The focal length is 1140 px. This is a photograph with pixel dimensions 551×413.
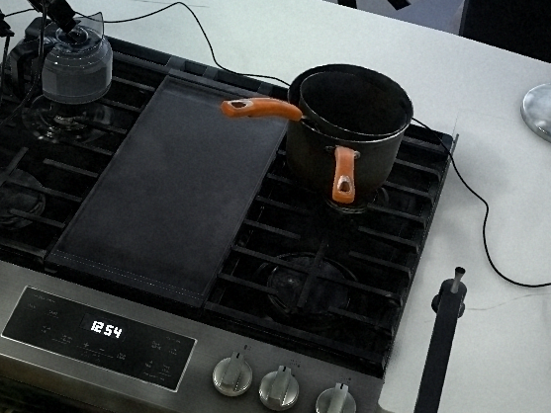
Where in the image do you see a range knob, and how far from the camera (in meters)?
[238, 372], 1.491 meters

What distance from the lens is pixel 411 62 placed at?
211.5cm

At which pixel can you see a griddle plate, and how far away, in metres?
(147, 237), 1.651 metres

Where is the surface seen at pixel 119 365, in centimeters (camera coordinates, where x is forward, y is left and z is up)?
(152.2, 20.8, -21.2)

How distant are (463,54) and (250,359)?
883 millimetres

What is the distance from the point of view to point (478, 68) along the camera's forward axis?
2.129 meters

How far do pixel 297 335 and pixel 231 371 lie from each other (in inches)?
4.45

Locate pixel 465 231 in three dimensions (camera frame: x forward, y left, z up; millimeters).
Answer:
(1785, -297, -39)

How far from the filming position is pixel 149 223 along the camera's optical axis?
167.3 cm

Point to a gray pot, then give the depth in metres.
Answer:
[342,178], 1.535 metres

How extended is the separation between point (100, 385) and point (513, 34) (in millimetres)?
1364

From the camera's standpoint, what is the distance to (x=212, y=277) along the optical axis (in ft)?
5.272

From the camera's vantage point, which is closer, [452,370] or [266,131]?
[452,370]

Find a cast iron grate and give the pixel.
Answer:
(313, 275)

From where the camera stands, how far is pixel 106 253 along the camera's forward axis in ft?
5.320

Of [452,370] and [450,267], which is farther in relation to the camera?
[450,267]

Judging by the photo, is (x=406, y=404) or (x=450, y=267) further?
(x=450, y=267)

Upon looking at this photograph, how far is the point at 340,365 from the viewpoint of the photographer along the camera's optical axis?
154.3cm

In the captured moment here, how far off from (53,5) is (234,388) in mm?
568

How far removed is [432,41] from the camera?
2.176 metres

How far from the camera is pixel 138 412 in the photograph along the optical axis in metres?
1.512
